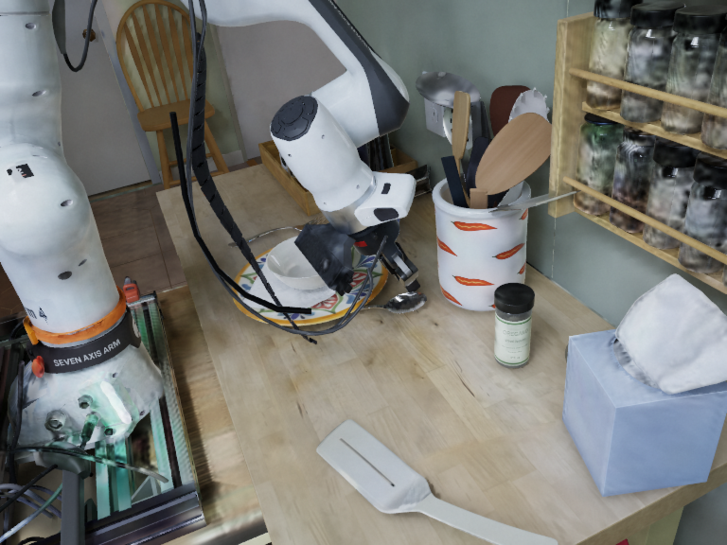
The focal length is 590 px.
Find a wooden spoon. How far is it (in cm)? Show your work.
Location: (506, 154)
Opposite edges: (470, 198), (547, 121)
Size in pixels = sqrt((547 - 470)**2 + (198 - 121)**2) = 109 px
Real size ~ 13.8 cm
Distance = focal length * real size / size in pixels = 590 * 13.8 / 109 = 74.7 cm
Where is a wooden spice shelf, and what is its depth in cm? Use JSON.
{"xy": [572, 28], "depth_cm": 62.2}
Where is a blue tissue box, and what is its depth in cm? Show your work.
Location: (644, 386)
Opposite edges: (644, 293), (644, 491)
Size in pixels = 491 - 293 = 198 px
Real size ~ 20.8 cm
Distance = focal length * real size / size in pixels = 590 * 20.8 / 198 = 62.0 cm
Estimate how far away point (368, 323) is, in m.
0.919
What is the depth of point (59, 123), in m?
0.710
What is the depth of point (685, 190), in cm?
59.1
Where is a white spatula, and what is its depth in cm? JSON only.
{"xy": [398, 480], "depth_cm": 66.6}
